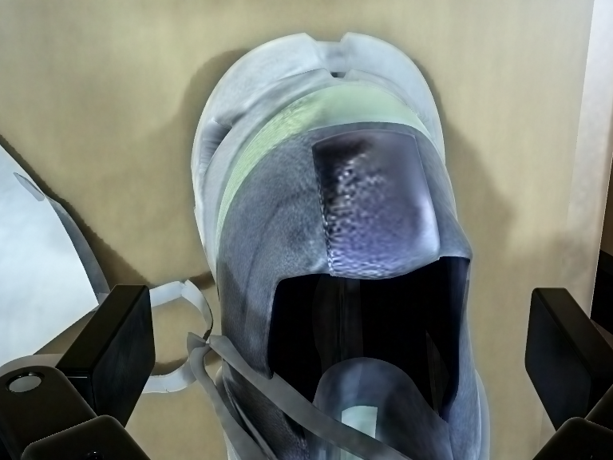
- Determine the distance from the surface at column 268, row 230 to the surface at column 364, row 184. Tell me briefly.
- Looks like 1.2 inches.
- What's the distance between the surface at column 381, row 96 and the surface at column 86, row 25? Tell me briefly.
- Best guess: 4.3 inches.
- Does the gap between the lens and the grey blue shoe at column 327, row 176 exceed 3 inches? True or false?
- True.
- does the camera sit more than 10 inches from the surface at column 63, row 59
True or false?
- False.
